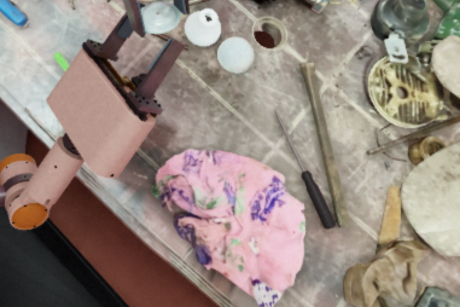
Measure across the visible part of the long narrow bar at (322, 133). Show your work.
True size ≈ 25.4 cm
Edge pixels: (306, 63), (345, 227)
Size in the image = √((345 − 306)² + (227 − 63)²) = 169 px
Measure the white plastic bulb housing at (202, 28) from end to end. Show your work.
True size ≈ 5.8 cm
Edge pixels: (202, 9), (202, 45)
Size in the image = 45 − 9 = 36 px
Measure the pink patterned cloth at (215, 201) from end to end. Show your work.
True size ≈ 23.1 cm
Edge pixels: (164, 165), (301, 262)
Size in the image = √((301 − 164)² + (262 − 165)²) = 168 px
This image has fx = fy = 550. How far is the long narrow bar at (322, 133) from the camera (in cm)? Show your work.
Distance = focal length × true size / size in the image = 550 × 25.4 / 169 = 82.7 cm
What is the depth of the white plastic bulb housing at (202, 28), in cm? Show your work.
Distance = focal length × true size / size in the image = 550 × 5.8 / 36 = 88.6 cm
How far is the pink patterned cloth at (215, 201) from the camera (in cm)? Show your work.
Distance = focal length × true size / size in the image = 550 × 23.1 / 168 = 75.6 cm
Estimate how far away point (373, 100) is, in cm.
86.3
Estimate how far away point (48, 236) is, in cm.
106.5
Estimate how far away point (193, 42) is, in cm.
86.1
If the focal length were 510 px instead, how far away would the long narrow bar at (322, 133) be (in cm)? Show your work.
Distance = focal length × true size / size in the image = 510 × 25.4 / 169 = 76.7 cm
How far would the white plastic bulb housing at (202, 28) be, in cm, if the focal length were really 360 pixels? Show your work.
Distance = focal length × true size / size in the image = 360 × 5.8 / 36 = 58.0 cm
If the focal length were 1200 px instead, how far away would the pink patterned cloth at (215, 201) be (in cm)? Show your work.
Distance = focal length × true size / size in the image = 1200 × 23.1 / 168 = 165.0 cm
